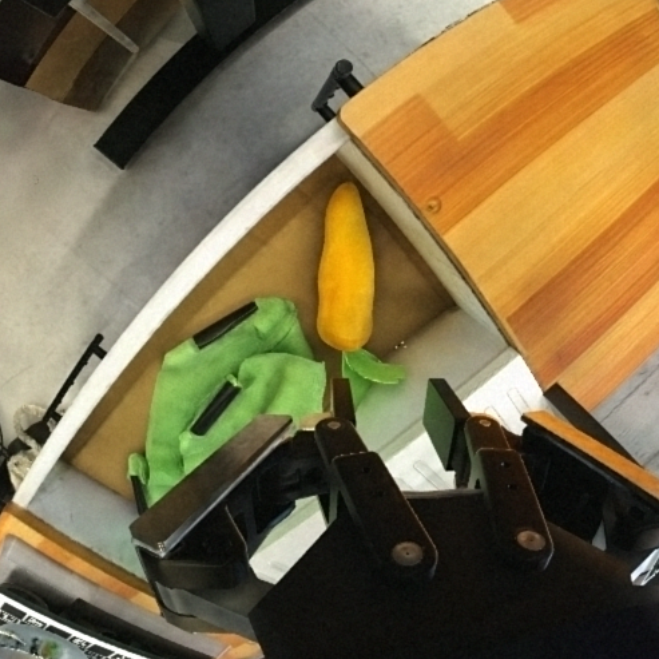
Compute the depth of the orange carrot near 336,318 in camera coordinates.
Approx. 25.6 cm.

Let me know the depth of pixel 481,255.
Approx. 19.8 cm.

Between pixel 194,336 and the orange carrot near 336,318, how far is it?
Approx. 9.6 cm.

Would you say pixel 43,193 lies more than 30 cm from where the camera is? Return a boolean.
True

